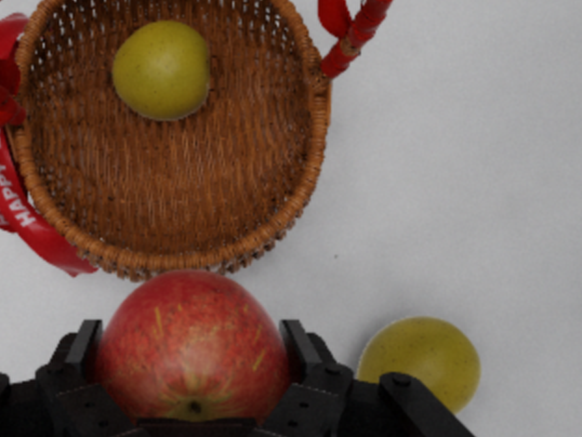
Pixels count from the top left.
<question>Of the yellow green fruit @ 140,73 and the brown wicker basket @ 171,179, is the latter farther from the camera? True or false?</question>
<answer>true</answer>
<question>From this vantage point, how far off is point 389,242? Report lengths in inches. Roughly is fine. Reply in plain English.</question>
<answer>The camera is separated from point 389,242 by 14 in.</answer>
<question>Check: point 307,304 nearer than 7 in to camera? True or false?</question>
<answer>false</answer>
<question>Point 538,283 is how far from the camera? Report lengths in inches. Roughly is fine. Reply in plain English.</question>
<answer>Along the camera's viewing axis, point 538,283 is 15 in out.</answer>
<question>i need the depth for point 317,233
Report lengths in inches. Roughly is fine. Reply in plain English.</question>
<answer>The picture puts point 317,233 at a depth of 14 in.</answer>
<question>At what distance from the camera does point 188,175 appear? Report lengths in inches. Roughly is fine. Reply in plain English.</question>
<answer>The camera is separated from point 188,175 by 13 in.</answer>
<question>Along the viewing direction, how far away is point 385,279? Report lengths in inches. Roughly is fine. Reply in plain English.</question>
<answer>Measured from the camera, point 385,279 is 14 in away.</answer>
